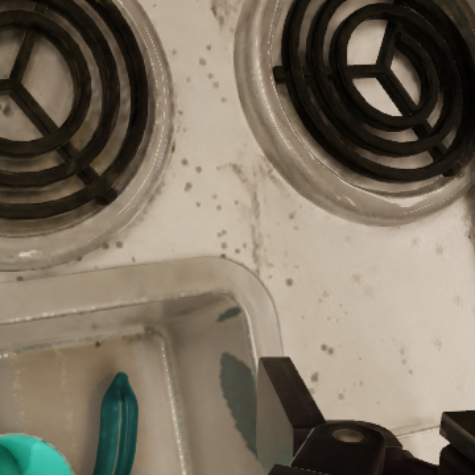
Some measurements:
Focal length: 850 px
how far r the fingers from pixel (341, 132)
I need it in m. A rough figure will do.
0.21 m

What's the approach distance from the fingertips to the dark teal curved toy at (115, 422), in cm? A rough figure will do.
17 cm

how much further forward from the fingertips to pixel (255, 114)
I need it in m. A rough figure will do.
0.18 m

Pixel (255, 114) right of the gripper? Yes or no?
yes

